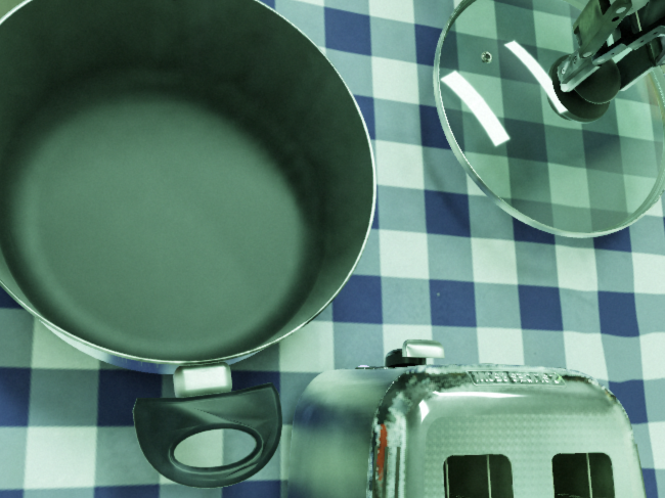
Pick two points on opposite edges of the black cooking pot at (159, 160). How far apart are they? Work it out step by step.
Actual size ≈ 26.1 cm
Opposite edges: (20, 304), (322, 51)
Size in pixels = √((322 − 20)² + (304 − 51)²) = 394 px
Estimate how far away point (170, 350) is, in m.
0.426
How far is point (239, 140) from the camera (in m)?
0.470
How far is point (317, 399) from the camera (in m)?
0.388
